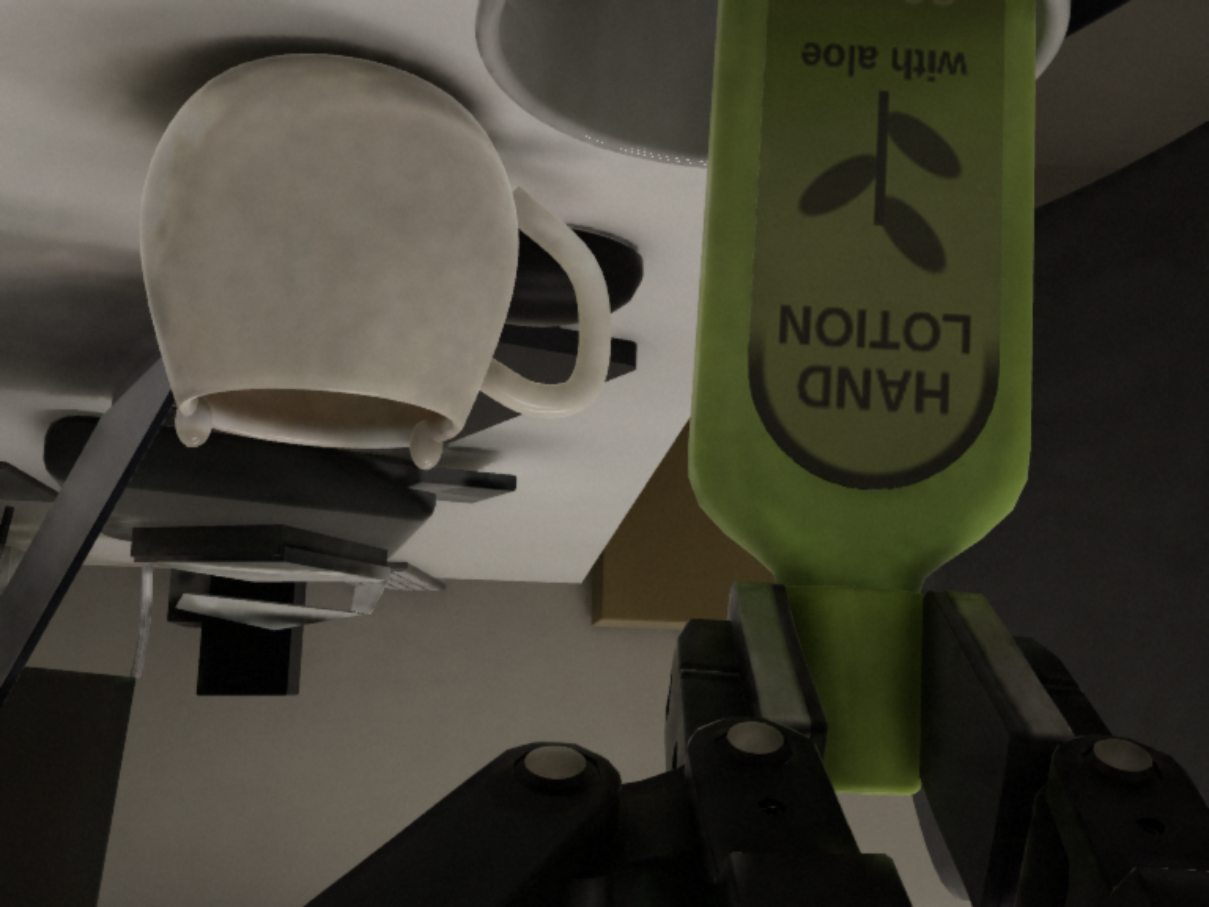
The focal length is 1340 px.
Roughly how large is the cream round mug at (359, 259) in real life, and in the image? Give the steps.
Physical size ≈ 15.0 cm
Endpoints: (140, 239), (605, 283)
Apparent size = sqrt((605 - 140)^2 + (283 - 239)^2) = 467 px
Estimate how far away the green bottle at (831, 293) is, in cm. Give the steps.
Physical size ≈ 4.1 cm
Endpoints: (699, 291), (1032, 297)
Apparent size = sqrt((1032 - 699)^2 + (297 - 291)^2) = 333 px
Distance = focal length * physical size / apparent size = 1340 * 4.1 / 333 = 16.5 cm
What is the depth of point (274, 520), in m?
1.033
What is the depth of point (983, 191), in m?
0.168
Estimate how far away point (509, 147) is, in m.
0.456
